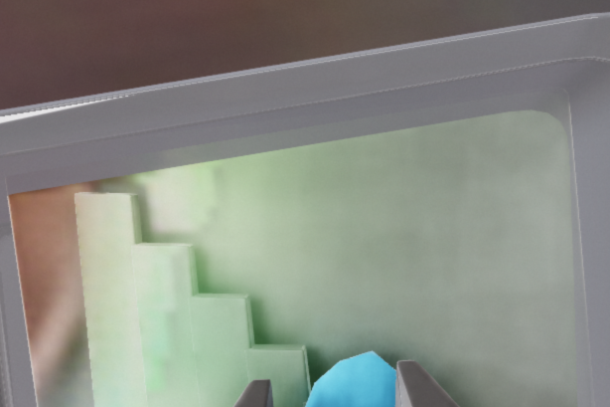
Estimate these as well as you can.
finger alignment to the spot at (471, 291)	0.02 m to the right; 0.01 m up.
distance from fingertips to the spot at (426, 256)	0.03 m.
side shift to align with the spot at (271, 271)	0.01 m to the left.
